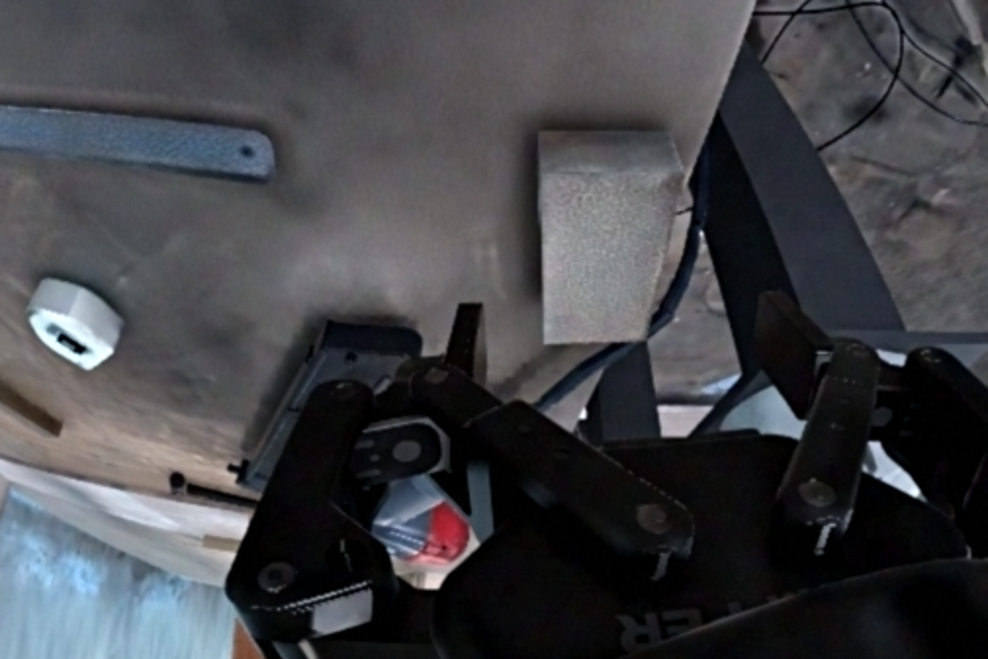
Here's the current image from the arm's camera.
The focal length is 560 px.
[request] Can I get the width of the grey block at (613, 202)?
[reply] Approx. 5.4 cm.
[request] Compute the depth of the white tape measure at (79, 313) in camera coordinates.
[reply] Approx. 28.7 cm.
